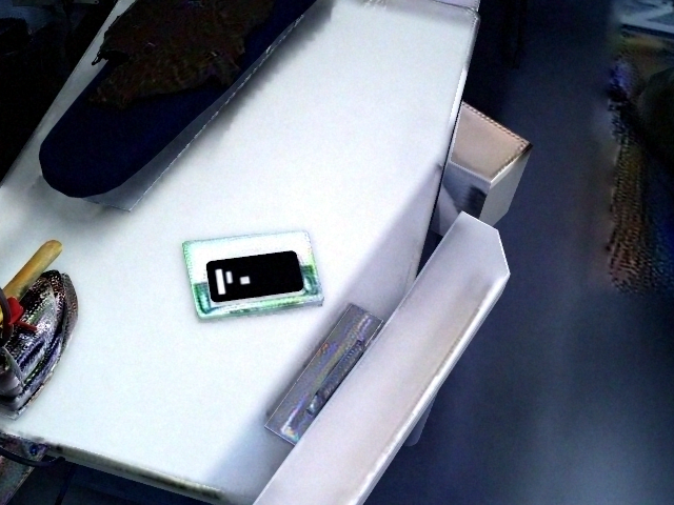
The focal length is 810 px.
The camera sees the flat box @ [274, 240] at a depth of 4.6 ft.
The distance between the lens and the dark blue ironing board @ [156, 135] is 4.4 ft.
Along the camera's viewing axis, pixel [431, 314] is 4.2 ft out.
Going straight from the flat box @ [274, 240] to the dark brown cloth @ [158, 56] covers 1.2 ft.
